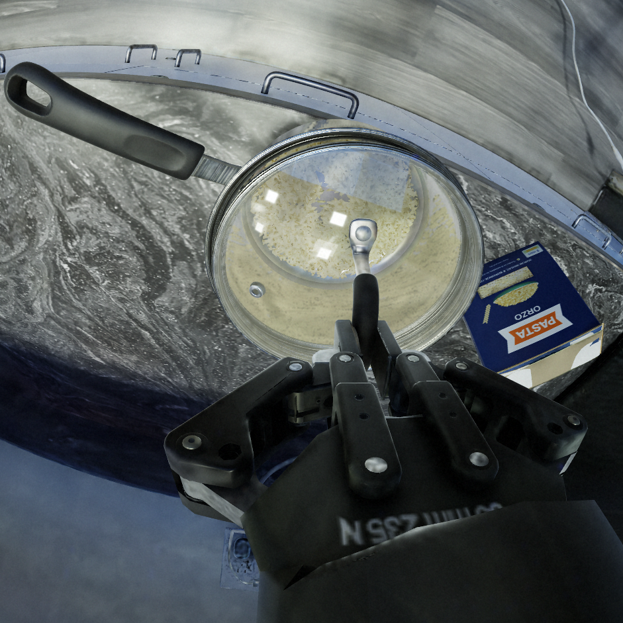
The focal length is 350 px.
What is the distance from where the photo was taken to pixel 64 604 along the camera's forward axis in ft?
1.02

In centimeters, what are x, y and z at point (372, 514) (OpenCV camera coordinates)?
(1.3, 4.3, 6.4)

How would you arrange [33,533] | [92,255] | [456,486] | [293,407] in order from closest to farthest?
1. [456,486]
2. [293,407]
3. [92,255]
4. [33,533]

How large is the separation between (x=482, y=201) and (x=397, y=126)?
0.723 feet

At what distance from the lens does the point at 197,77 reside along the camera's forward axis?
0.33 meters

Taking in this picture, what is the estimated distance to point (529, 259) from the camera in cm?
29.8

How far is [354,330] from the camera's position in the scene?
0.15 m

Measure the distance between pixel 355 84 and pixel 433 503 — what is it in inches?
44.68

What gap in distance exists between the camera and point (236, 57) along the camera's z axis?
2.778 feet

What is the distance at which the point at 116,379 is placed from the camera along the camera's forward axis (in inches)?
18.23

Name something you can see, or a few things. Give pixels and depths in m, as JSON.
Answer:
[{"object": "silver pan", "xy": [76, 106], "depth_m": 0.121}]

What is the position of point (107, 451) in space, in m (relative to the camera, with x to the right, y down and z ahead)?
(-0.379, 0.258, 0.531)

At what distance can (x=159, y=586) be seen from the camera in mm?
405

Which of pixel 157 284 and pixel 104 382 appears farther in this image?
pixel 104 382

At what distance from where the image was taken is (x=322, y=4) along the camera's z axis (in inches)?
29.04

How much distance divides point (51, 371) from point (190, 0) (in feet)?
3.50

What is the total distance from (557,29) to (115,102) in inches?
53.36

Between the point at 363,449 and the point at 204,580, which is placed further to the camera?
the point at 204,580
